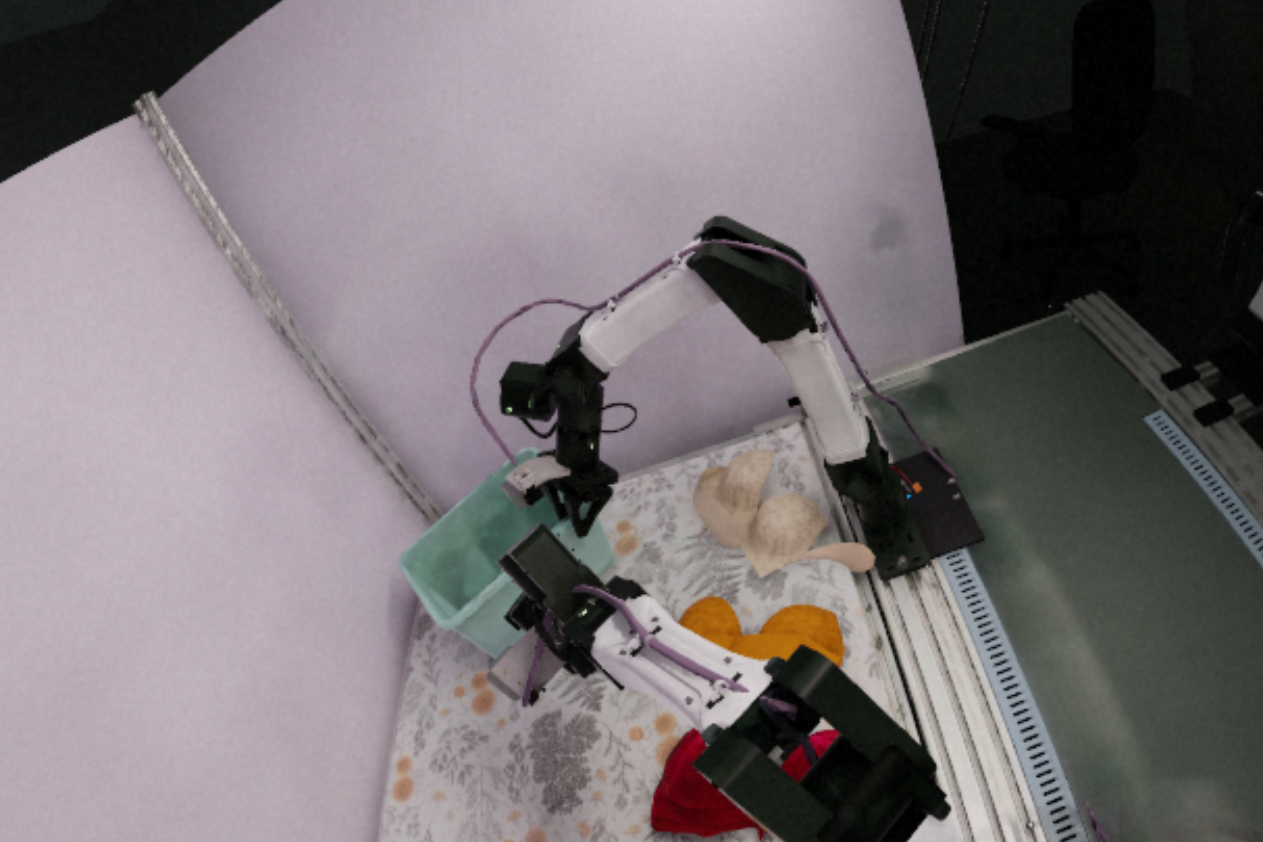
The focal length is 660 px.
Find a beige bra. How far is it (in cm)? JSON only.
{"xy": [775, 541], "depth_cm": 88.3}
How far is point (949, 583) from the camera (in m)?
0.752
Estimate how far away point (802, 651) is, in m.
0.340
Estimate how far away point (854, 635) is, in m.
0.757
